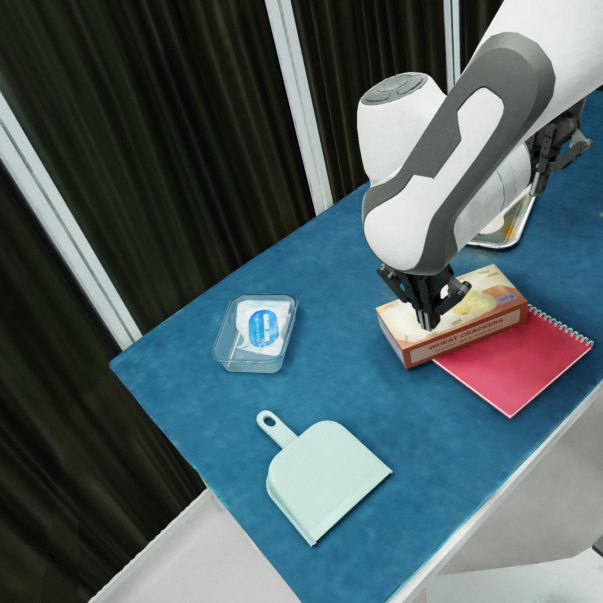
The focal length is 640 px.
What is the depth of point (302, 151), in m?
1.304
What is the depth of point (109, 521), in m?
1.373
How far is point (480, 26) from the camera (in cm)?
149.9
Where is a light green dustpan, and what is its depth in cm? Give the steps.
Pixel: (300, 474)
Opposite edges: (269, 495), (343, 426)
Size in pixels = sqrt((343 - 269)**2 + (495 - 426)**2) = 101 px
True size ~ 13.4 cm
Depth = focal length * true size / size in pixels = 640 * 13.4 / 101 = 84.9 cm
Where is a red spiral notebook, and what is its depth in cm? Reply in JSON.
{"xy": [525, 370], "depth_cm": 89.1}
